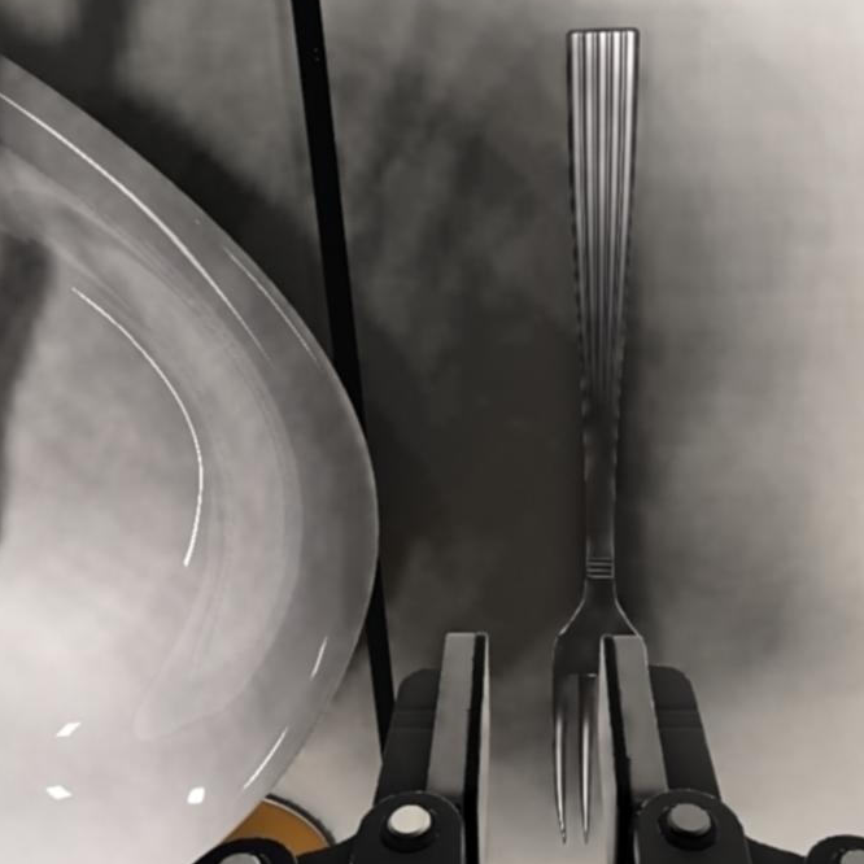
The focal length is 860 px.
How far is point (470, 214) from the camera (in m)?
0.184
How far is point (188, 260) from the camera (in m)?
0.155
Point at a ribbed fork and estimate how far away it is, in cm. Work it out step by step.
Location: (597, 283)
Edge pixels: (595, 695), (609, 28)
Size in pixels = sqrt((609 - 595)**2 + (695 - 28)**2) = 667 px
True size ~ 15.7 cm
Depth = focal length * true size / size in pixels = 860 * 15.7 / 667 = 20.2 cm
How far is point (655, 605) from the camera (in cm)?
21.7
